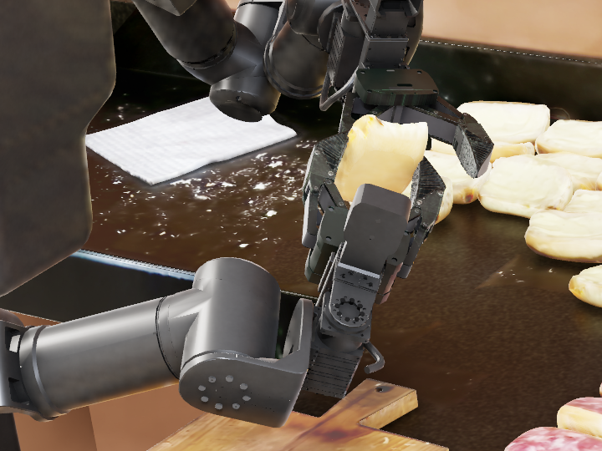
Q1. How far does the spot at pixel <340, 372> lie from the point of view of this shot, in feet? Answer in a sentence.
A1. From the look of it, the spot at pixel <340, 372> is 7.9 feet from the camera.

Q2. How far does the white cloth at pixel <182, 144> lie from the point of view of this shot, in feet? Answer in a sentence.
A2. From the look of it, the white cloth at pixel <182, 144> is 11.7 feet from the camera.

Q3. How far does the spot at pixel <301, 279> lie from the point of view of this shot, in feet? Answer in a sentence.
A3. From the look of it, the spot at pixel <301, 279> is 10.4 feet from the camera.

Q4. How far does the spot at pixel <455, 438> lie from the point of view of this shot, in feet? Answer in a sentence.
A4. From the look of it, the spot at pixel <455, 438> is 9.1 feet from the camera.

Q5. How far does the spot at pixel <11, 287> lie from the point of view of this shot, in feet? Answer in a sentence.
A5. From the look of it, the spot at pixel <11, 287> is 9.3 feet from the camera.

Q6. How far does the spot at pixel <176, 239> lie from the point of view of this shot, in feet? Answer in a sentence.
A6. From the look of it, the spot at pixel <176, 239> is 10.8 feet from the camera.

